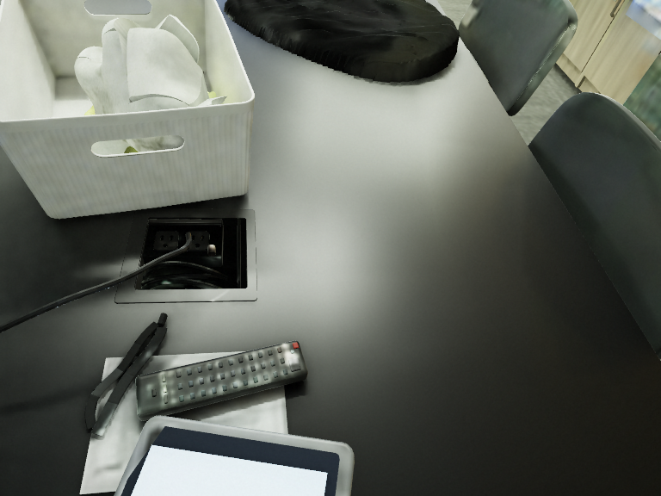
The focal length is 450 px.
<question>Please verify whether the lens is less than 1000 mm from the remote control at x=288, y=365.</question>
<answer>Yes</answer>
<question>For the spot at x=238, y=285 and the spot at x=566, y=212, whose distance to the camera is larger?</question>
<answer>spot at x=566, y=212</answer>
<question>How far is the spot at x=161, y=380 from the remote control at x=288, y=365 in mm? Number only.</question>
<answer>131</answer>
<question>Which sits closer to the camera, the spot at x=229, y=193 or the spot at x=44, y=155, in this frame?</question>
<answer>spot at x=44, y=155</answer>
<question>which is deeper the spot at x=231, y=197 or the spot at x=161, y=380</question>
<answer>spot at x=231, y=197</answer>
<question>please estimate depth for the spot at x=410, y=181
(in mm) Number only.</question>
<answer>751</answer>
